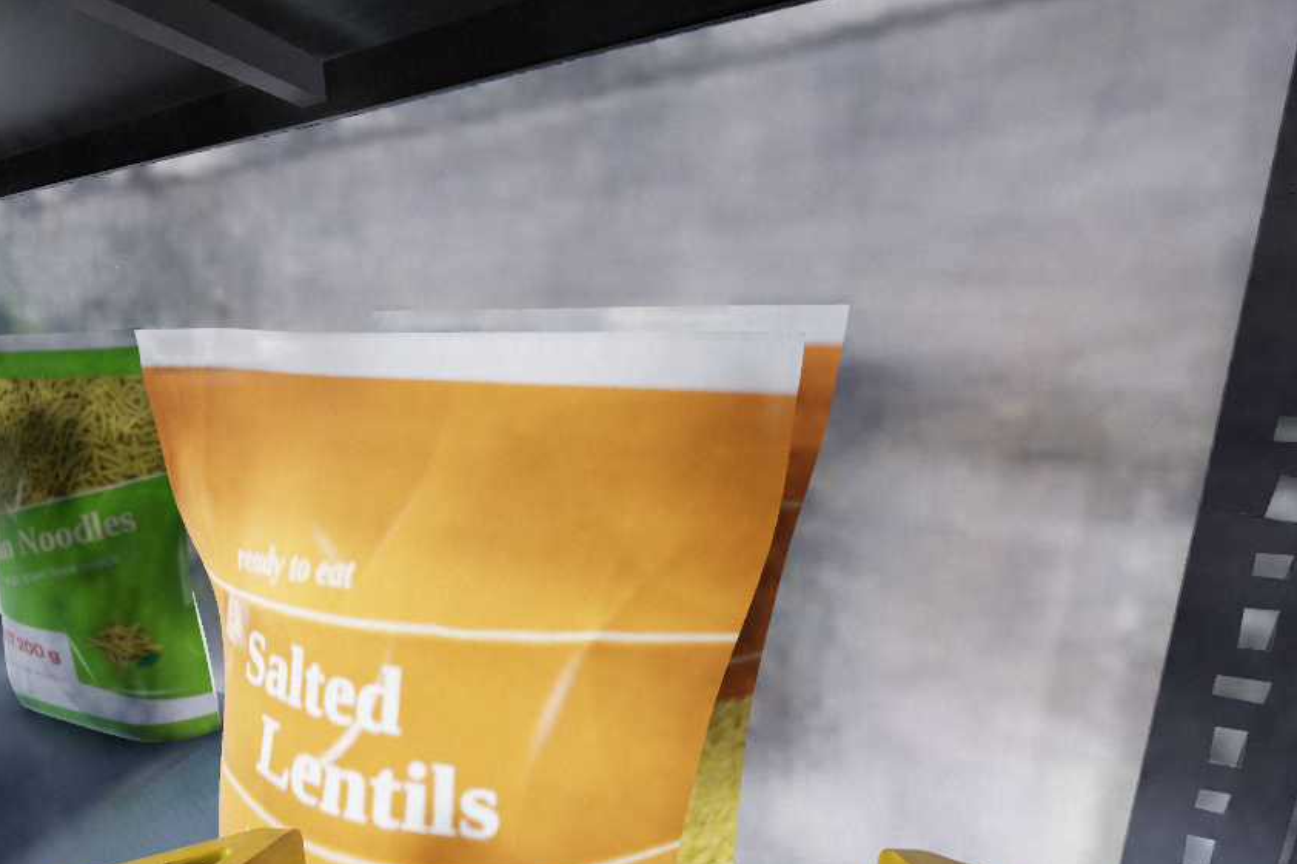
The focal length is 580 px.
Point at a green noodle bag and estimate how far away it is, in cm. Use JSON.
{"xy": [99, 586], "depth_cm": 34.6}
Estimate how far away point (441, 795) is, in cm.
11.9
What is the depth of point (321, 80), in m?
0.27
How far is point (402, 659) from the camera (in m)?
0.12
